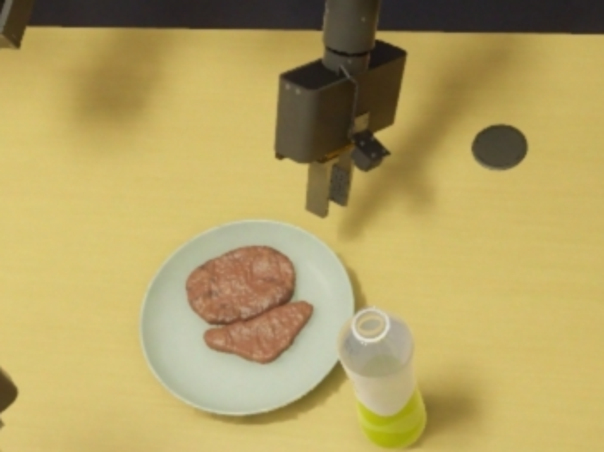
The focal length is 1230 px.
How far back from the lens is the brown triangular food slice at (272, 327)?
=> about 122 centimetres
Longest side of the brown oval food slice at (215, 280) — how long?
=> about 11 centimetres
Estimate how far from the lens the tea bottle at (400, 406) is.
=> about 108 centimetres
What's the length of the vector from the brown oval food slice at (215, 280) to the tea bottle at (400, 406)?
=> about 27 centimetres
